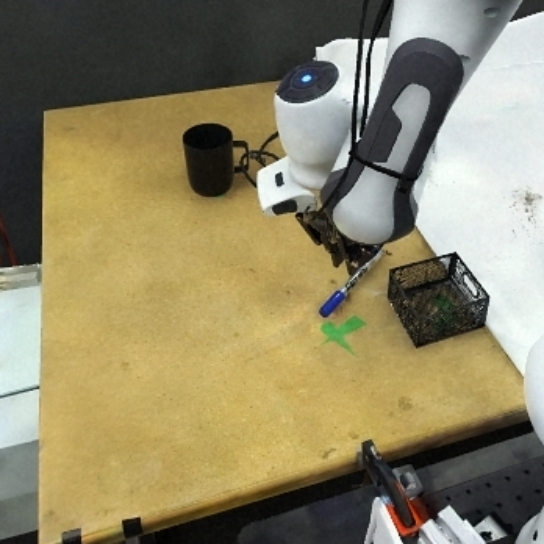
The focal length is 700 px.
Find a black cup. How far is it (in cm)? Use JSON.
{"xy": [202, 168], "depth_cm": 116.1}
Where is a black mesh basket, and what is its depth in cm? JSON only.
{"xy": [393, 282], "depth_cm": 100.1}
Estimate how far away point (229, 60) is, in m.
1.513
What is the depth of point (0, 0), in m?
1.289
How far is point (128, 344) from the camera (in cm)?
95.0
